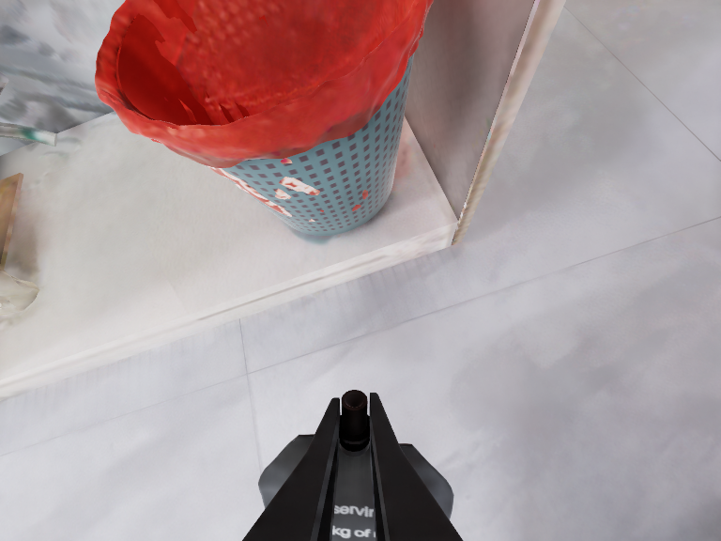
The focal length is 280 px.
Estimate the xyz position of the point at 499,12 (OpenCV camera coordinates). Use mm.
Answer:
(91, -167, 182)

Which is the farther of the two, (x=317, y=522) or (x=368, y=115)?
(x=368, y=115)

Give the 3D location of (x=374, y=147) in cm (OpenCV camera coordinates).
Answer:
(1.3, -11.4, 26.0)

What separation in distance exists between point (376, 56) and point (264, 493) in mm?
257

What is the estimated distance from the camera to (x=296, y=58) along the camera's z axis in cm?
37.0

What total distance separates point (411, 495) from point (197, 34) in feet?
1.437

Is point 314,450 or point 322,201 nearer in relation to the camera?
point 314,450

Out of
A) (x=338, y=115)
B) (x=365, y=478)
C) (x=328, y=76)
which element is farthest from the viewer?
(x=328, y=76)

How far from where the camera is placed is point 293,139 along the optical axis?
0.190m

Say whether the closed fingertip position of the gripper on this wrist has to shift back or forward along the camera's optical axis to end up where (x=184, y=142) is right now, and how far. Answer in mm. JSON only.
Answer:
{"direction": "forward", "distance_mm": 65}

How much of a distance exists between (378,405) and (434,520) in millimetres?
46

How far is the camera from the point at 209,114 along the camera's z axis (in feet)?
1.097

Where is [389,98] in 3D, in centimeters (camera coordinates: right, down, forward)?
(2.3, -13.8, 22.3)

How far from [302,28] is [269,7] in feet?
0.131

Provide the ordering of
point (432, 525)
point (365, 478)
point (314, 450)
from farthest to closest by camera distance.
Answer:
point (365, 478) > point (314, 450) > point (432, 525)

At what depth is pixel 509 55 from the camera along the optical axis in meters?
0.187

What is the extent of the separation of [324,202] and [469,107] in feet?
0.542

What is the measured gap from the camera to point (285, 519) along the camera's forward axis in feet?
0.220

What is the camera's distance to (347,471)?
12.7 centimetres

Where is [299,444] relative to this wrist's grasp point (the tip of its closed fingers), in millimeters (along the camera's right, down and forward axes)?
(-25, 20, 3)

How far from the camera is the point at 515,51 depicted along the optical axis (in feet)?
0.589

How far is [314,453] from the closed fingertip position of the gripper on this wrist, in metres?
0.038

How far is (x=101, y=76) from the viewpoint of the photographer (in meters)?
0.220

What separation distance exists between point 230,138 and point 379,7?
24.2cm

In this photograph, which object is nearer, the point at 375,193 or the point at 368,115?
the point at 368,115

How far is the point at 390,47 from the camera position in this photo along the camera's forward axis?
17.8cm

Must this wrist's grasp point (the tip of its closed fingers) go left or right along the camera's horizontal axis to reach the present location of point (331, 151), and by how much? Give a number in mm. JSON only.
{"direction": "left", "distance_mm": 21}
